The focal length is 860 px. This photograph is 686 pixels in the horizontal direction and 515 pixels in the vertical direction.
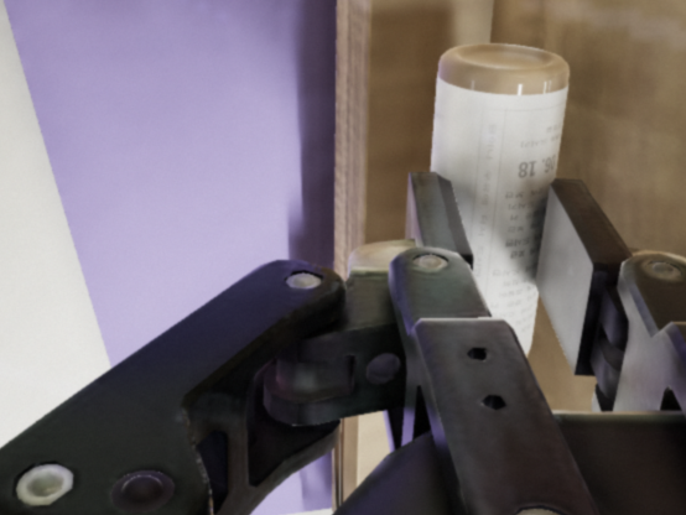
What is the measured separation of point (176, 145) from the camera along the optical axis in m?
0.237

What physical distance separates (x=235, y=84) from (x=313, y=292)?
12.8 centimetres

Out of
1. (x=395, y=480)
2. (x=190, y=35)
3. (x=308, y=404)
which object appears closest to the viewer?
(x=395, y=480)

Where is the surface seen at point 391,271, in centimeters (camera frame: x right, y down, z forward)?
(0.7, 0.2, 12.3)

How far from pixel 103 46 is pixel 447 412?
170 mm

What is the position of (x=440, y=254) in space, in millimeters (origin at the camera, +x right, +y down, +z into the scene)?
(14, 0, 127)

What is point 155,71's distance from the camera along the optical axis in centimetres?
22.7

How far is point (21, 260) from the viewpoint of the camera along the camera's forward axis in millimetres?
251

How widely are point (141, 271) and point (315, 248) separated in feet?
0.169

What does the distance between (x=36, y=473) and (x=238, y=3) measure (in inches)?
6.43

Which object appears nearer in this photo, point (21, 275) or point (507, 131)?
point (507, 131)

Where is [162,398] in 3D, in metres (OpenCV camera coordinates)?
(-0.020, 0.015, 0.094)

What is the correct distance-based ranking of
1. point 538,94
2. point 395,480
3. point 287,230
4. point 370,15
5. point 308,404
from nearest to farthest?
point 395,480, point 308,404, point 538,94, point 370,15, point 287,230

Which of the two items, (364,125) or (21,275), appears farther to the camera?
(21,275)

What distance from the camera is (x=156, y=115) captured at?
23.3cm

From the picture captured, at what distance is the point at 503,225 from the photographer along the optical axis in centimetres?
16.0

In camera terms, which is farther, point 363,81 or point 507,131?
point 363,81

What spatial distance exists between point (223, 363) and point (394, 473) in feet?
0.081

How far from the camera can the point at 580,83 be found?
7.10 inches

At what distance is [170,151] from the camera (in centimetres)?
23.7

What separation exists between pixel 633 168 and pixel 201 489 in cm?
12.1

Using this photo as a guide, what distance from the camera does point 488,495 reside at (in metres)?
0.076

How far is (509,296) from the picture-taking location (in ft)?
0.550
